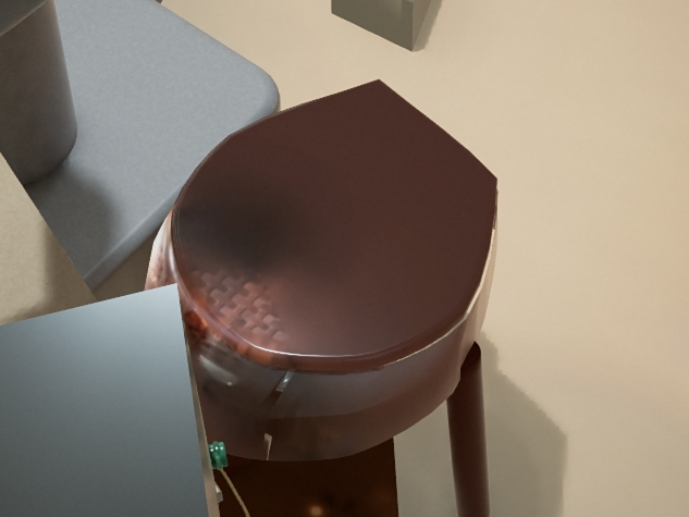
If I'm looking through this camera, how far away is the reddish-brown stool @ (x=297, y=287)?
229 cm
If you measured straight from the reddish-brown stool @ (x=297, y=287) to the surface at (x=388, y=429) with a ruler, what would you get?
19 cm
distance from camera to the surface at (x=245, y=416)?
226 cm
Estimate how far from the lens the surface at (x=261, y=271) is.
231 cm
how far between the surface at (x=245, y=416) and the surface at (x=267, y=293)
14 cm
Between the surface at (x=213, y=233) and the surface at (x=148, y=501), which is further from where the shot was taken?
the surface at (x=213, y=233)
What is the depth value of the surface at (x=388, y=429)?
229 cm
